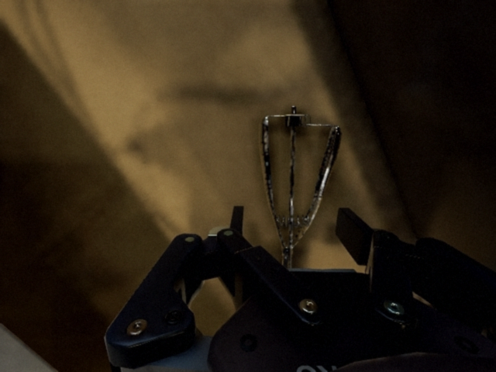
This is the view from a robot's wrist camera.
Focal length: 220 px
1. Gripper-to-silver metal utensil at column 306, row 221 alignment offset, please.
1. 22mm to the left and 19mm down
2. 22mm to the right and 19mm down
2
2. The spot at column 303, row 183 is on the left or the right of the end effector?
1. right
2. left
1
3. Do we move right or left to line up with the spot at column 310, row 16?
1. right
2. left
1
4. side-to-side offset of the spot at column 49, row 174 from fingertips
1. 212mm to the left
2. 212mm to the right
1
5. Vertical misalignment, gripper frame, to the spot at column 49, row 174: how much and which way? Answer in millimeters.
20mm up
6. camera to the silver metal utensil distance pls
1. 43mm
2. 201mm
3. 93mm
2
7. What is the forward (approach-axis) distance from the jaw tips to the spot at column 303, row 183?
1. 83mm
2. 18mm
3. 8mm
4. 38mm
4
8. how far is the spot at column 303, row 183 off the gripper line vertically in the hand cam
Answer in millimeters.
14mm up
